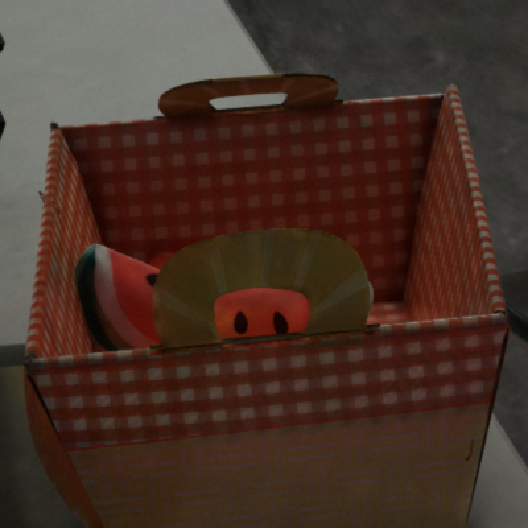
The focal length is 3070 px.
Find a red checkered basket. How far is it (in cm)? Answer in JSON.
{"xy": [127, 185], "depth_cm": 135.5}
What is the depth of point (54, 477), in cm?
115.5
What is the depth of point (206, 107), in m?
1.349
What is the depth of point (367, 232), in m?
1.361
